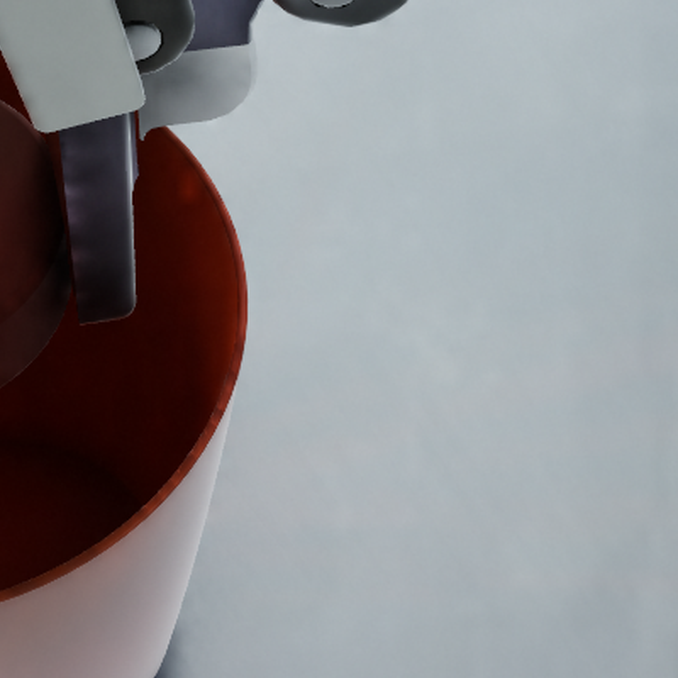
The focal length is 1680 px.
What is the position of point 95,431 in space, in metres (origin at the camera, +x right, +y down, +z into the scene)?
(-0.038, 0.015, 0.262)

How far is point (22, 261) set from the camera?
17.2cm

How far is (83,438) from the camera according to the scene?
0.871 ft

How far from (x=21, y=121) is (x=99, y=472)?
0.097 meters

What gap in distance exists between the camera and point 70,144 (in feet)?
0.502

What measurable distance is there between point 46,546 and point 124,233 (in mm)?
107

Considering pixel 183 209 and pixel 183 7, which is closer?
pixel 183 7

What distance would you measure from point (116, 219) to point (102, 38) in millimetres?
35

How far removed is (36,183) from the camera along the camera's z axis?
178mm

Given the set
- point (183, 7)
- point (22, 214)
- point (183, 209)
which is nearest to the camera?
point (183, 7)

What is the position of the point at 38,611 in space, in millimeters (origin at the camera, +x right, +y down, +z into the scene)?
(-32, 29, 176)

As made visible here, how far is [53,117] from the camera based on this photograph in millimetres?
137

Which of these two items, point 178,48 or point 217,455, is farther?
point 217,455

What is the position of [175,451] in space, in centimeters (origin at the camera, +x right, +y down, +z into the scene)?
(-2.4, 1.6, 24.3)

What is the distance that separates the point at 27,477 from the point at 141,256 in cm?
5.9

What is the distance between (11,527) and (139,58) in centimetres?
13.5

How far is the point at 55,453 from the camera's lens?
0.269 metres

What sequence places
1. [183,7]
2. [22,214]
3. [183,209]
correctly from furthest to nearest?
[183,209], [22,214], [183,7]

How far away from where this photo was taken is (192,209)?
0.672 ft

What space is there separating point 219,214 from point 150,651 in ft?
0.216

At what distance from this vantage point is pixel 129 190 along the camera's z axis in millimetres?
162

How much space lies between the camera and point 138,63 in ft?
0.474
